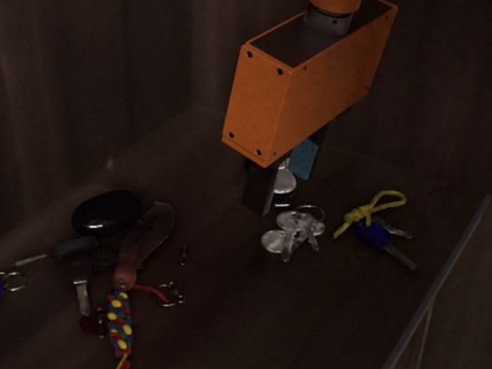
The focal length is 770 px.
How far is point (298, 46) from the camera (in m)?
0.56
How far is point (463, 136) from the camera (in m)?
0.76
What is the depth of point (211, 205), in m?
0.75
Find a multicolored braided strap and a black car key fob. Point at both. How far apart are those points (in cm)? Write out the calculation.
Multicolored braided strap: at (120, 319), depth ≈ 60.3 cm
Black car key fob: at (123, 207), depth ≈ 70.9 cm
Offset in the image plane ≈ 8.2 cm
Depth offset = 70.9 - 60.3 = 10.6 cm
Distance = √(offset in the image plane² + depth offset²) = √(8.2² + 10.6²) = 13.4 cm
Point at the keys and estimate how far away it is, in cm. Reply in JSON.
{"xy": [368, 234], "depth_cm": 70.0}
